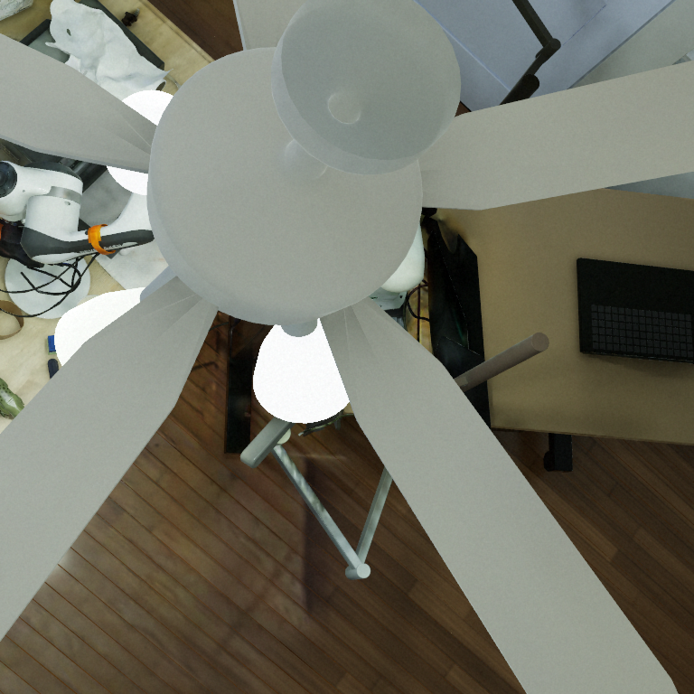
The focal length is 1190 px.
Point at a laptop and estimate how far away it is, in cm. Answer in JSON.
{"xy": [639, 318], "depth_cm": 297.0}
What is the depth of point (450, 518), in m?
1.143
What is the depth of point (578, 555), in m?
1.157
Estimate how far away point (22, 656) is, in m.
3.173
